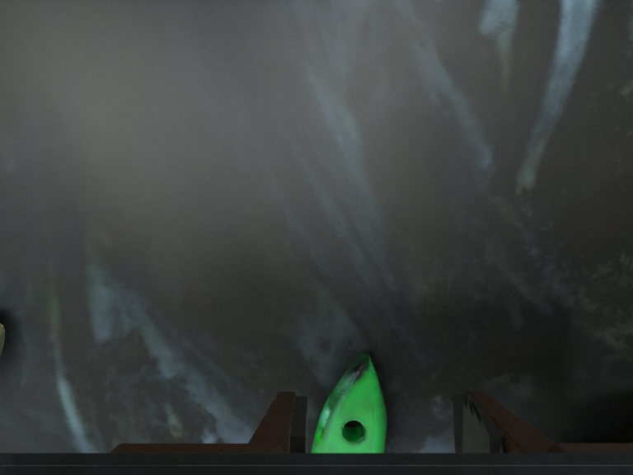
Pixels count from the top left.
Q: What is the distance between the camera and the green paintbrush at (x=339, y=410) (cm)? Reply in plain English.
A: About 22.3 cm from the camera.
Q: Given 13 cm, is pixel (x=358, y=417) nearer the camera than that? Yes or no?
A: no
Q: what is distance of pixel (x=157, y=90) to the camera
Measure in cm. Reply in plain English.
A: Maybe 21.5 cm.
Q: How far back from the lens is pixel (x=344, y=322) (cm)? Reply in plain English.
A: I'd say 22.8 cm.
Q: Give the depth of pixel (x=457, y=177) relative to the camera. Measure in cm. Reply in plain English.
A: It's roughly 22.0 cm from the lens.
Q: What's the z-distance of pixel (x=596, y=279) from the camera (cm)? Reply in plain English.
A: Looks like 22.6 cm.
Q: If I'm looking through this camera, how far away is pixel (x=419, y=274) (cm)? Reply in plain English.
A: About 22.6 cm.
